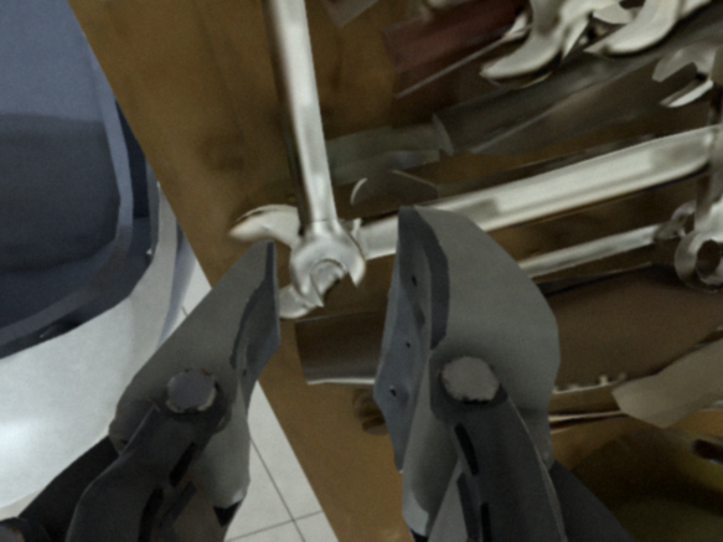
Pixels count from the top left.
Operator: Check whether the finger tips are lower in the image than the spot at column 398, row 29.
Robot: Yes.
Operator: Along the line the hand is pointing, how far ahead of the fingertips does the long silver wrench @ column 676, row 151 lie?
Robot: 2.8 in or so.
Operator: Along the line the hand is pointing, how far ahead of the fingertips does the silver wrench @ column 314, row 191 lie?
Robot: 2.5 in or so.
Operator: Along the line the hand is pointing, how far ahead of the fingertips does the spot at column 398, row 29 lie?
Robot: 3.4 in or so.
